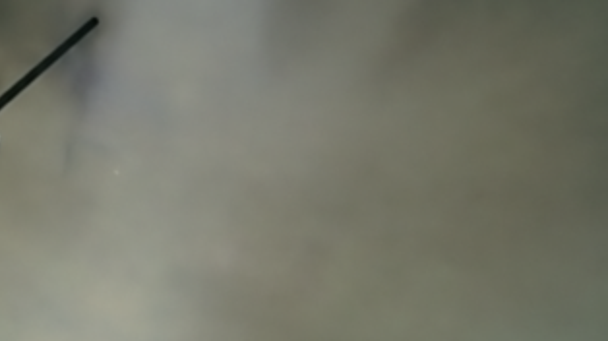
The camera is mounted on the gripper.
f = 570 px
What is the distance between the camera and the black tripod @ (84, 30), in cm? about 32.7 centimetres
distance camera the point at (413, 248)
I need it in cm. about 44.4 centimetres
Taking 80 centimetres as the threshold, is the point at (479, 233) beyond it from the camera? no
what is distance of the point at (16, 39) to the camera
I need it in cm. about 35.5 centimetres
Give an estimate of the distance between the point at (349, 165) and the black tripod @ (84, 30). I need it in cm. about 19.2 centimetres
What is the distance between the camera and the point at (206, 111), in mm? about 379 millimetres
